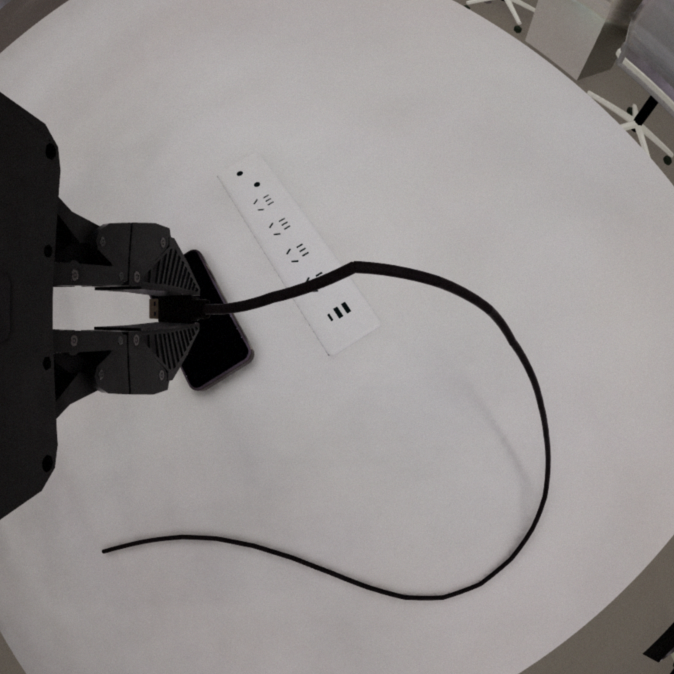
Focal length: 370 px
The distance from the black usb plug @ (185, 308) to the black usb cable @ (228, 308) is 3.0cm.
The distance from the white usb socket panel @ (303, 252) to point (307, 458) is 22.0cm.
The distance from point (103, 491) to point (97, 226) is 38.7cm.
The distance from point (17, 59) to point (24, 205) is 154.6cm.
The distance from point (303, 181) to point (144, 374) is 35.9cm.
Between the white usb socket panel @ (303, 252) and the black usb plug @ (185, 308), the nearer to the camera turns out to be the black usb plug.
